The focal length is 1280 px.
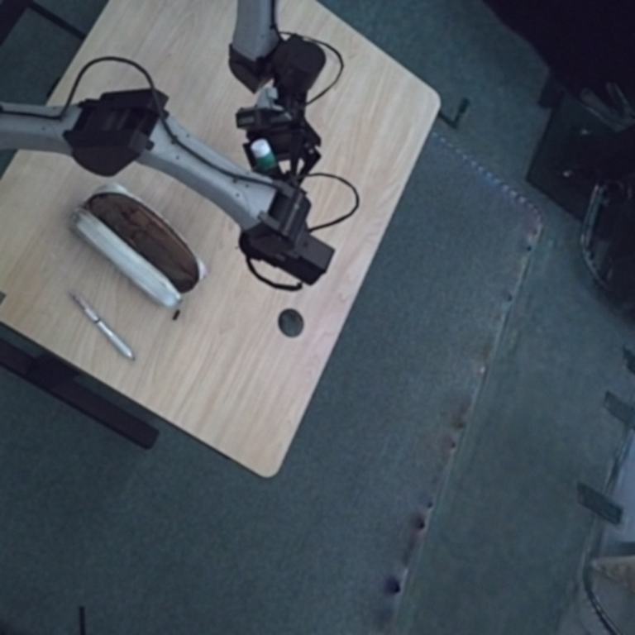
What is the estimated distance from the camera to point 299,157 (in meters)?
1.905

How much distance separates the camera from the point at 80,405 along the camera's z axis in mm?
2525

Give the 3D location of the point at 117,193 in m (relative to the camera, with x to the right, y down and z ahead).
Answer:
(-0.300, -0.187, 1.917)

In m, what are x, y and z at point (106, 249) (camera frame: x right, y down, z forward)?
(-0.310, -0.100, 1.875)

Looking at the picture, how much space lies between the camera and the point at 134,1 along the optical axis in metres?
2.085

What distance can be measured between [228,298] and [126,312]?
17.8cm

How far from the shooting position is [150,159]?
1.599m

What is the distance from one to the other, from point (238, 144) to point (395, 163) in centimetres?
30.8

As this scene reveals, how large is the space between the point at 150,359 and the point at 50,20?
1.027m

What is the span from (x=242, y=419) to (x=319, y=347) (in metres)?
0.190

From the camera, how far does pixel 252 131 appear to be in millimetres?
1948

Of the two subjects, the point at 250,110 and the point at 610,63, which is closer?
the point at 250,110

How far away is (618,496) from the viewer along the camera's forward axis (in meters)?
3.174

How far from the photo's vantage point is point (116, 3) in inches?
81.44

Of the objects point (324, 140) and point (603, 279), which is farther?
point (603, 279)

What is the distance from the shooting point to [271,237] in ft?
5.441

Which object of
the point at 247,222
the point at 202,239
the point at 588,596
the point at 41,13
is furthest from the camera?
the point at 588,596

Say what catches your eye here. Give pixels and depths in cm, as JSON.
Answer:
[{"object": "white pencil case", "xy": [175, 261], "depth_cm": 196.8}]
